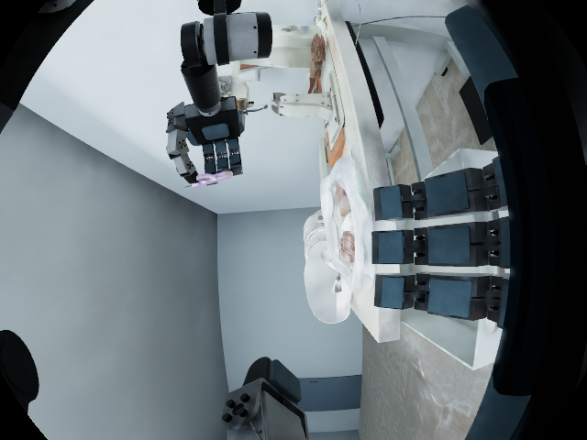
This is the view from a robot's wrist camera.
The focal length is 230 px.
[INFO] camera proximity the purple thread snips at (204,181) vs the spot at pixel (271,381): The spot at pixel (271,381).
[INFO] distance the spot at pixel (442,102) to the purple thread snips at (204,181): 1457 mm.
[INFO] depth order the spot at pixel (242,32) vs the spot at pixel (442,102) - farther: The spot at pixel (442,102).
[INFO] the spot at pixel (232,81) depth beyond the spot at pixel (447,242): 463 mm.
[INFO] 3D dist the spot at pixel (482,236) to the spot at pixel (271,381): 139 mm.
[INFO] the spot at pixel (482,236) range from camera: 101 mm.
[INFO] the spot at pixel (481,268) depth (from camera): 139 mm.
